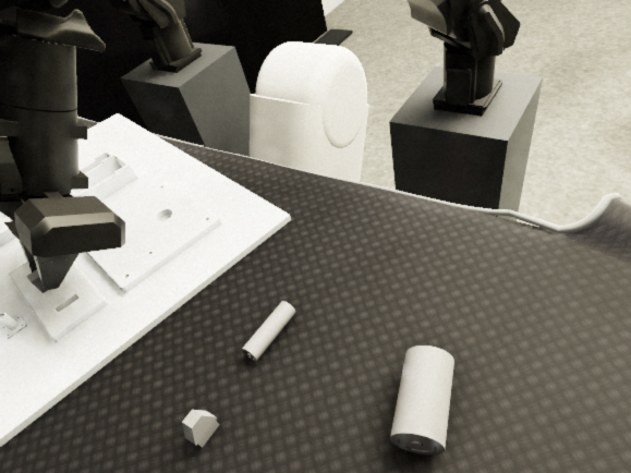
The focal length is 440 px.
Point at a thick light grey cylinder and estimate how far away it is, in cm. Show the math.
Pixel: (411, 419)
Edges: (415, 453), (434, 346)
Size in pixels = √((434 − 415)² + (453 − 346)²) = 109 px
Real size ≈ 6.6 cm
Depth = focal length × real size ÷ size in pixels = 440 × 6.6 ÷ 109 = 26.6 cm
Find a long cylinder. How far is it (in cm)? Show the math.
Pixel: (282, 313)
Edges: (247, 356), (290, 304)
Size in pixels = √((290 − 247)² + (356 − 304)²) = 67 px
Real size ≈ 5.1 cm
Depth = focal length × real size ÷ size in pixels = 440 × 5.1 ÷ 67 = 33.5 cm
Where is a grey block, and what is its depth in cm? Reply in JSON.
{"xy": [196, 424], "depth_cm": 28.4}
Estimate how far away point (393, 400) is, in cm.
30.0
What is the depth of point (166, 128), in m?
0.776
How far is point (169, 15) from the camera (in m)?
0.657
